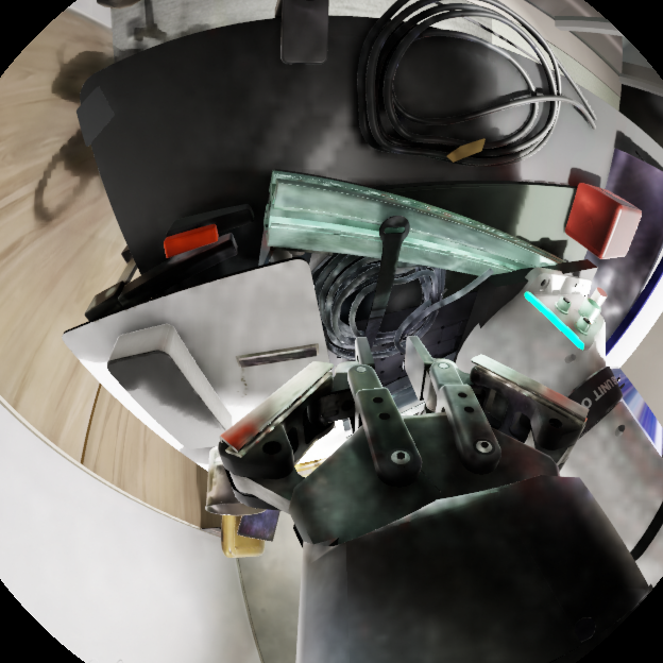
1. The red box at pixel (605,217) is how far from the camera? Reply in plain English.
The red box at pixel (605,217) sits 7.6 inches from the camera.
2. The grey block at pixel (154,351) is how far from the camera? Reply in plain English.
The grey block at pixel (154,351) sits 5.8 inches from the camera.
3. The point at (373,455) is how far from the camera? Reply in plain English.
The point at (373,455) sits 2.9 inches from the camera.
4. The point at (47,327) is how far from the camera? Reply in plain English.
The point at (47,327) sits 13.4 inches from the camera.
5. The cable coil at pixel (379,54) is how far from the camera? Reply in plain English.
The cable coil at pixel (379,54) sits 4.8 inches from the camera.
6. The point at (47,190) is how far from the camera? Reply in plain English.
The point at (47,190) sits 12.7 inches from the camera.
